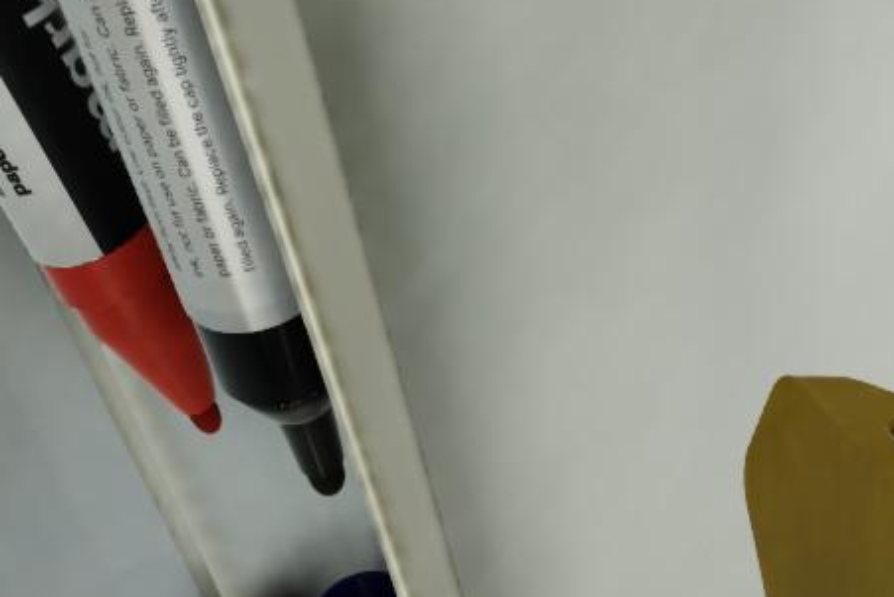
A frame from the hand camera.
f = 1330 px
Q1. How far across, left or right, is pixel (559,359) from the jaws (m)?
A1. right 0.07 metres

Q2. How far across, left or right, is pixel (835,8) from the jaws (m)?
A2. right 0.17 metres

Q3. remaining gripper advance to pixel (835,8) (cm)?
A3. roughly 27 centimetres

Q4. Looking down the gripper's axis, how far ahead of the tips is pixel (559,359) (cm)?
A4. roughly 14 centimetres

